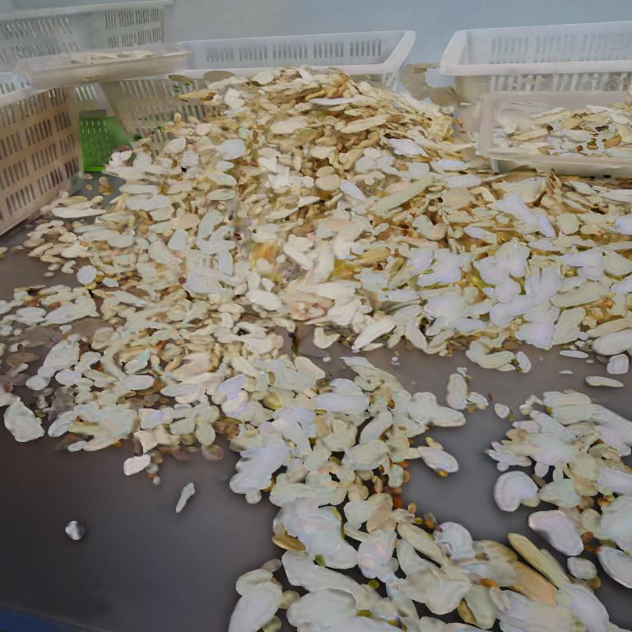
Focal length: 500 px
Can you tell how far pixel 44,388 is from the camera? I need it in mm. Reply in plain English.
482 mm from the camera.

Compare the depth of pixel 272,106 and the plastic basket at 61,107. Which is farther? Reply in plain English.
The farther one is the plastic basket at 61,107.

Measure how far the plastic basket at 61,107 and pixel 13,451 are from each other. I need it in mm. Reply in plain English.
Approximately 671 mm.

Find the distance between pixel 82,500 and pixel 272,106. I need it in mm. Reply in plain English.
My estimate is 487 mm.

